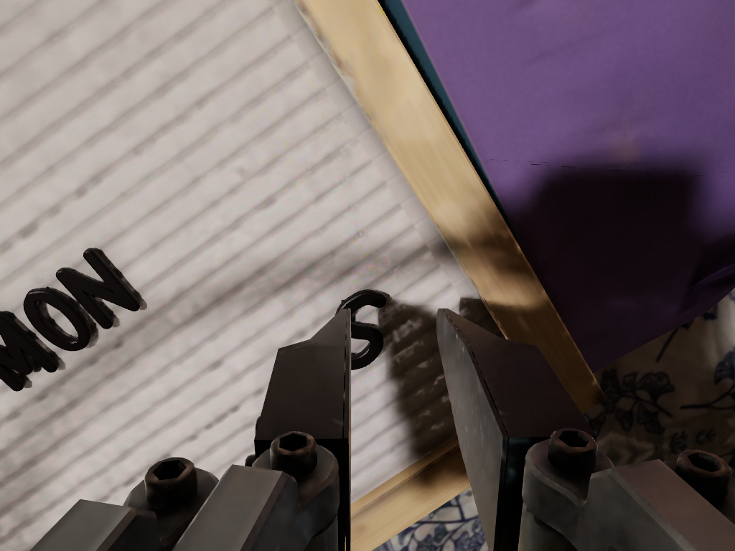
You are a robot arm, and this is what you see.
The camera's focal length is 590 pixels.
Depth to point (x=590, y=275), please. Answer in meters.
0.185
Depth to point (x=141, y=521), please. Answer in meters.
0.052
Depth to point (x=291, y=347), please. Answer in meters.
0.099
Depth to point (x=557, y=45), please. Answer in meters.
0.154
Depth to point (x=309, y=326), please. Answer in meters.
0.156
Depth to point (x=611, y=114), please. Answer in meters.
0.161
Give the depth of point (x=588, y=67) relative to the camera. Answer in meters.
0.157
Please compute the straight-line distance between point (x=590, y=275) and point (x=557, y=45). Answer in meters.
0.070
